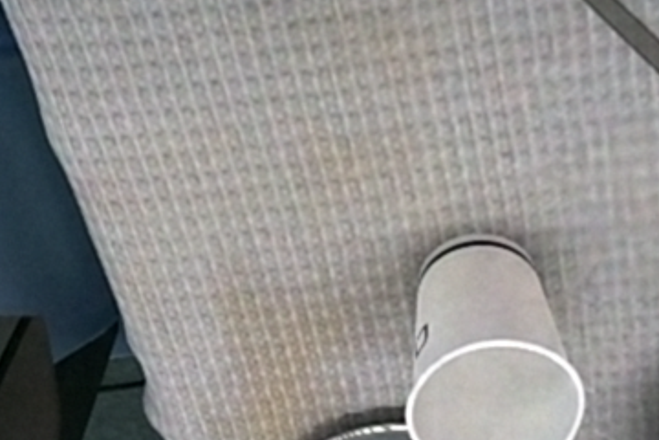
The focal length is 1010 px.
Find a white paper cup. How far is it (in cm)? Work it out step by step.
Position in the image: (471, 325)
Edge pixels: (415, 349), (571, 364)
Size in the image = √((571 - 415)² + (364 - 349)²) = 157 px
Actual size ≈ 6.7 cm
Distance = focal length · actual size / size in the image = 1010 · 6.7 / 157 = 43.1 cm
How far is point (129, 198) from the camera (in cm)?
46.6
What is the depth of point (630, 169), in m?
0.460
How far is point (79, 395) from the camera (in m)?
0.875
